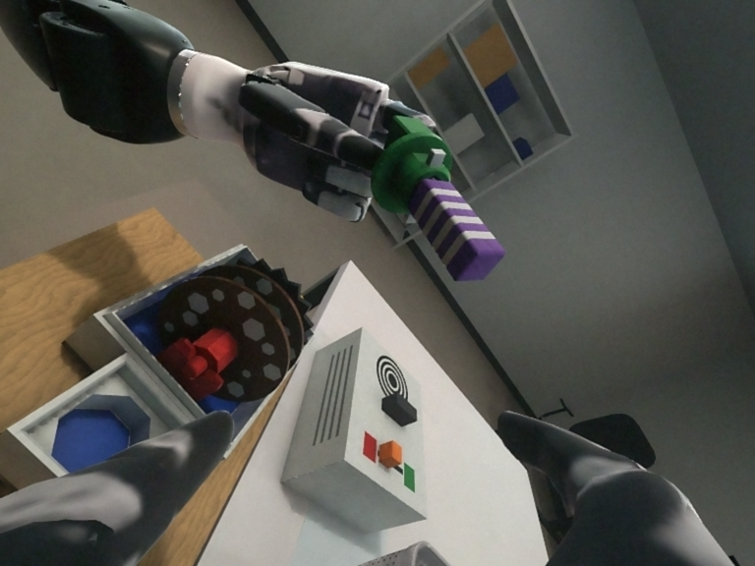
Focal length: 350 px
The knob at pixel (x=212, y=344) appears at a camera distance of 25.3 centimetres.
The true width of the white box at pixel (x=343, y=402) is 15.4 centimetres.
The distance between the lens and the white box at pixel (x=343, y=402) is 36.1 centimetres.
